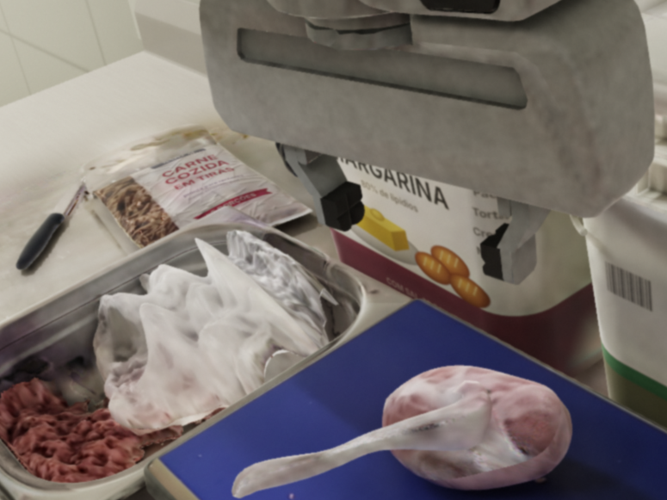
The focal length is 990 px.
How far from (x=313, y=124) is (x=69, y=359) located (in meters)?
0.51

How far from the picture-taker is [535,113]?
1.096ft

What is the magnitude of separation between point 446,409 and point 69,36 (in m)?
1.70

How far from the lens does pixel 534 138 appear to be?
340mm

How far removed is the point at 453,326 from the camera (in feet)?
2.21

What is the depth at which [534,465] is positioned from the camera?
1.652 ft

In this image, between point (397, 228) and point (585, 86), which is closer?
point (585, 86)

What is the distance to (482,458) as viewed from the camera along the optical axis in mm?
504

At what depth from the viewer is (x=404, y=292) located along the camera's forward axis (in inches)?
32.18

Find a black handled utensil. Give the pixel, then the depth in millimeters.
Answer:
(46, 234), 1115 millimeters

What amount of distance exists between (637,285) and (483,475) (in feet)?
0.49

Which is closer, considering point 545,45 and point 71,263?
point 545,45

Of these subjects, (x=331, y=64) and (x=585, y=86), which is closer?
(x=585, y=86)

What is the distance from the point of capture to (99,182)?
1.21 meters

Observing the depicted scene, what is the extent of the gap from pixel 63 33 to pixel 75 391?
52.72 inches

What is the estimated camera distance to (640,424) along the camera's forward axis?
56.7cm

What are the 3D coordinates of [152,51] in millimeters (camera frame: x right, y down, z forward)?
(-300, -330, 1627)

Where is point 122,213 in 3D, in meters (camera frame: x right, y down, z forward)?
(-0.238, -0.041, 1.108)
